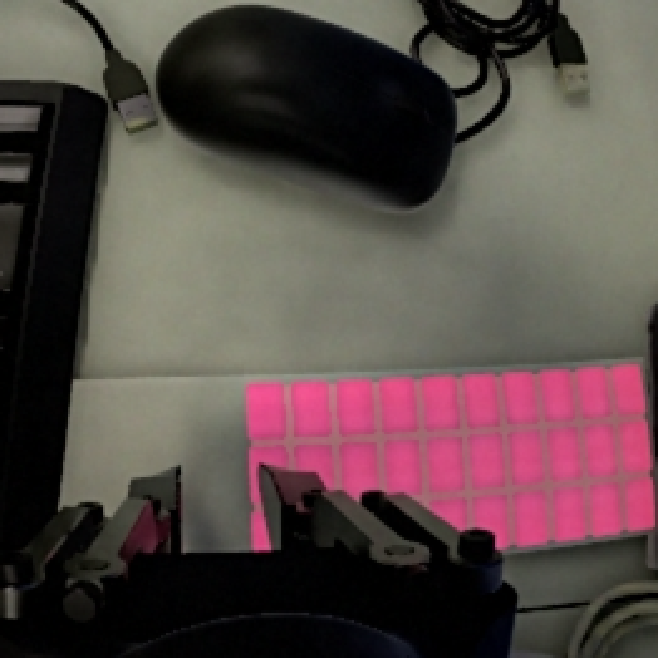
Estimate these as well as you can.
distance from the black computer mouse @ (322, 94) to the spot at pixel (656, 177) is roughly 15.8 centimeters
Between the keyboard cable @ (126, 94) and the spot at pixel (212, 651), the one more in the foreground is the spot at pixel (212, 651).
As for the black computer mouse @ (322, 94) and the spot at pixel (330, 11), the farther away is the spot at pixel (330, 11).
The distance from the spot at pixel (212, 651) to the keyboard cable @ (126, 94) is 22.7 centimeters.
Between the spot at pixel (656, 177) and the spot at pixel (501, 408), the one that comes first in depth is the spot at pixel (501, 408).
